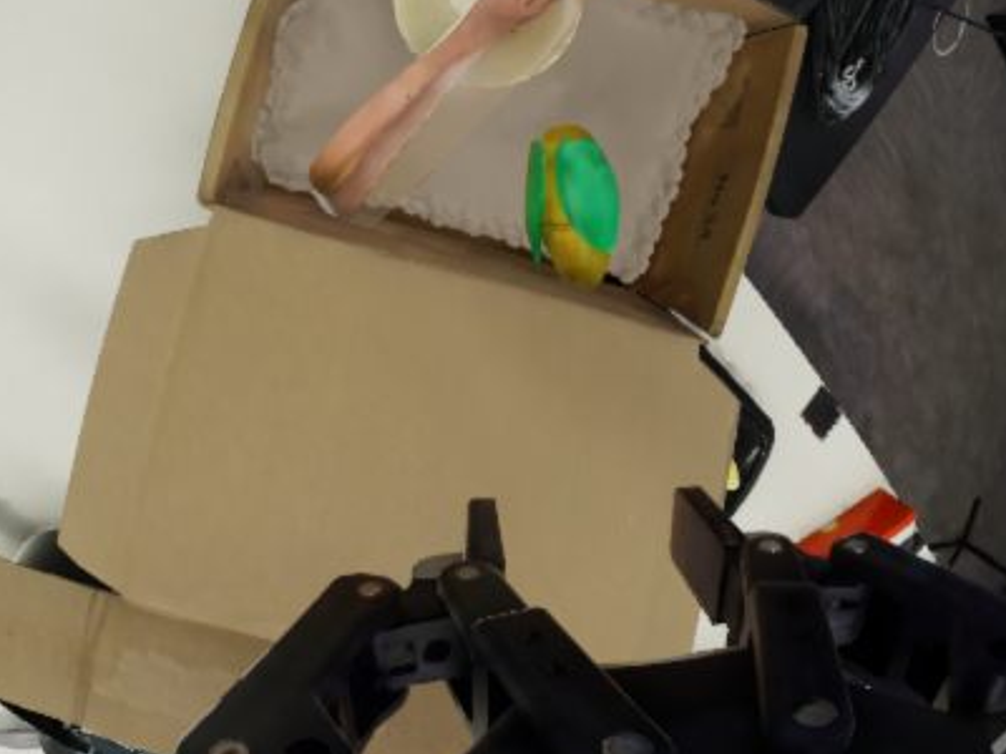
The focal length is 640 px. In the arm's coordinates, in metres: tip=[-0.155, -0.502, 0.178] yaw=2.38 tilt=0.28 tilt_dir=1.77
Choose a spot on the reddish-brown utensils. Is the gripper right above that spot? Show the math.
Reddish-brown utensils: at (529, 21)
Where the gripper would land: (486, 386)
Error right in the image ≈ 0.028 m
Error up in the image ≈ 0.145 m
Image right, in the arm's axes = (cos(yaw), sin(yaw)) = (cos(2.38), sin(2.38)) = (-0.724, 0.690)
Image up, in the arm's axes = (-sin(yaw), cos(yaw)) = (-0.690, -0.724)
Move = error right × image right + error up × image up = 0.028 × (-0.724, 0.690) + 0.145 × (-0.690, -0.724) = (-0.120, -0.086) m
New position = tip + move = (-0.155, -0.502) + (-0.120, -0.086) = (-0.275, -0.588) m
Distance to move = √((-0.120)² + (-0.086)²) = 0.148 m
Lined up (within 0.02 m)? 0.148 ≥ 0.02, so no
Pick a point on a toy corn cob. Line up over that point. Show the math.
Toy corn cob: at (572, 219)
Where the gripper would land: (486, 386)
Error right in the image ≈ 0.055 m
Error up in the image ≈ 0.057 m
Image right, in the arm's axes = (cos(yaw), sin(yaw)) = (cos(2.38), sin(2.38)) = (-0.724, 0.690)
Image up, in the arm's axes = (-sin(yaw), cos(yaw)) = (-0.690, -0.724)
Move = error right × image right + error up × image up = 0.055 × (-0.724, 0.690) + 0.057 × (-0.690, -0.724) = (-0.079, -0.003) m
New position = tip + move = (-0.155, -0.502) + (-0.079, -0.003) = (-0.234, -0.505) m
Distance to move = √((-0.079)² + (-0.003)²) = 0.079 m
Lined up already (within 0.02 m)? 0.079 ≥ 0.02, so no
